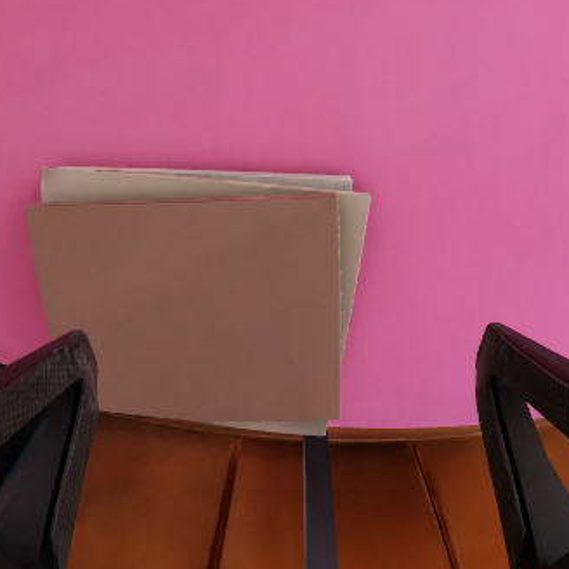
The camera is separated from pixel (337, 337) by 31 centimetres.
The brown book @ (165, 295) lies at a distance from pixel (406, 96) of about 23 centimetres.
Measured in 3D, the distance from pixel (337, 337) to pixel (191, 476) is 74 centimetres.
Depth comparison of pixel (191, 476) and the brown book @ (165, 295): the farther is pixel (191, 476).
The estimated depth of pixel (241, 302) from the camera is 30 centimetres.
The range from the camera to pixel (209, 505) is 81 centimetres.
The image puts pixel (557, 132) at a depth of 29 centimetres.
The camera is separated from pixel (406, 96) by 29 centimetres.
